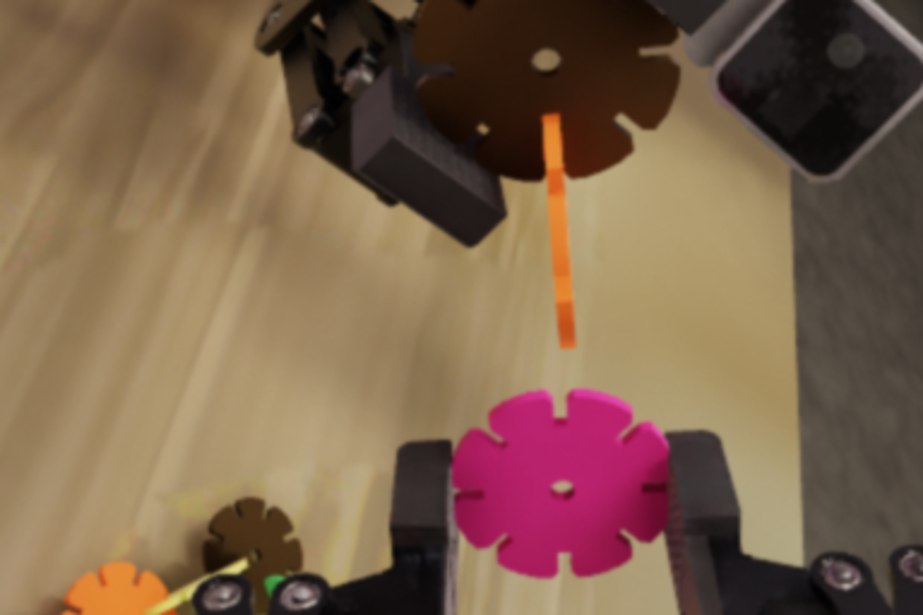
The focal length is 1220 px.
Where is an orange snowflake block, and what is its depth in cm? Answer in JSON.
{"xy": [563, 303], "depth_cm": 14.4}
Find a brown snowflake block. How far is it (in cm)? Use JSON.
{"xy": [491, 32], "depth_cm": 14.5}
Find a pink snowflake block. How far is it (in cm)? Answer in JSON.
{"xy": [539, 520], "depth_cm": 17.6}
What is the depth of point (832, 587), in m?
0.147
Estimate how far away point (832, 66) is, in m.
0.298
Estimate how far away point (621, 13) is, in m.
0.144
